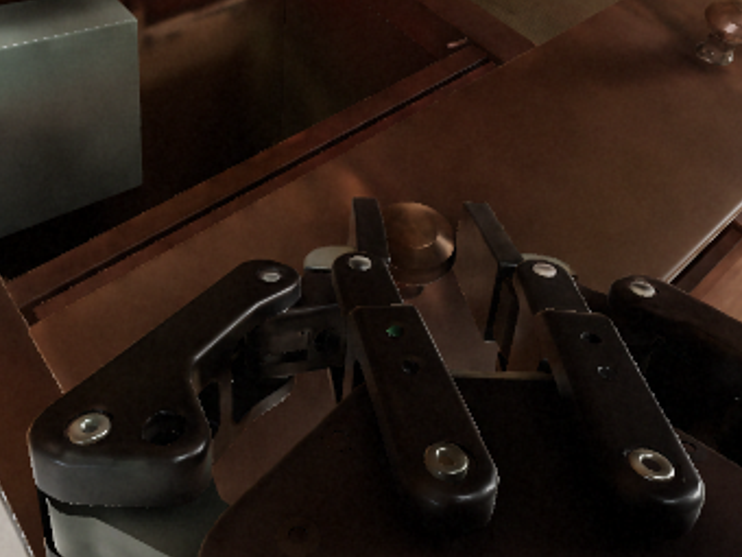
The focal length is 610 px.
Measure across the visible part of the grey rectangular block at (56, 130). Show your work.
Actual size ≈ 20.5 cm
Opposite edges: (15, 2), (82, 207)
Size in the image = √((82 - 15)² + (207 - 2)²) = 216 px
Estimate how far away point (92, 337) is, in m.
0.16
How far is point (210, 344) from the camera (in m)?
0.10
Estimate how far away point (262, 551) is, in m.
0.07
